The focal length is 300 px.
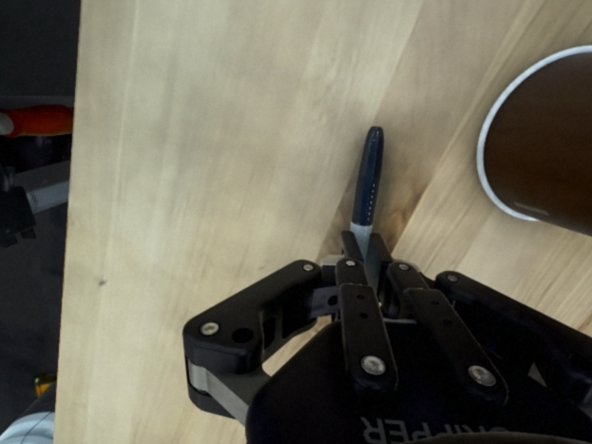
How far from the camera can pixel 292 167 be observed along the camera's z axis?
16.8cm

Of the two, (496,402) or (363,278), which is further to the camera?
(363,278)

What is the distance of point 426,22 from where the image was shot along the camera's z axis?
13.9 centimetres

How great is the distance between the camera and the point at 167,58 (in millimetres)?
151

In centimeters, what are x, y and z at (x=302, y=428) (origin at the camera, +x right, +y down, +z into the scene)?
(0.1, 4.3, 6.3)

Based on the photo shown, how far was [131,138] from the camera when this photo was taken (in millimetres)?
166

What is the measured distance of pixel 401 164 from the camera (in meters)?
0.164

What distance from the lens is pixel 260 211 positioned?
0.584ft

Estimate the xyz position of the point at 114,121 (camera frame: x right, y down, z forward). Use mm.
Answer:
(-97, -54, 163)

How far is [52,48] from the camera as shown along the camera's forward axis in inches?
37.40

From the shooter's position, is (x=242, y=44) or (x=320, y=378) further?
(x=242, y=44)

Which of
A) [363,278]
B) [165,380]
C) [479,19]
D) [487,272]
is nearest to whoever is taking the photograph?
[363,278]

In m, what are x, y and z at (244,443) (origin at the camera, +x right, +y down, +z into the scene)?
(-0.043, 0.188, 0.256)

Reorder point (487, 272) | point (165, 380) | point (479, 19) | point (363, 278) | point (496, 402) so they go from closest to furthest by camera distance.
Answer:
point (496, 402) < point (363, 278) < point (479, 19) < point (487, 272) < point (165, 380)

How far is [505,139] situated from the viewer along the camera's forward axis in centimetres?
14.0

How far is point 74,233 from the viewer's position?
0.190 meters

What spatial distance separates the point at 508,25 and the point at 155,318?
264 mm

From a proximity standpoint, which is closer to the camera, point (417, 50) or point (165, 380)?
point (417, 50)

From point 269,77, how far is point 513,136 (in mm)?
120

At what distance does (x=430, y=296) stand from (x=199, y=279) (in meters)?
0.148

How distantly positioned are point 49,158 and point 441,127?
0.454m

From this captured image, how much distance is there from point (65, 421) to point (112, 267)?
166 millimetres

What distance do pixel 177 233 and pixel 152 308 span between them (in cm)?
6.2
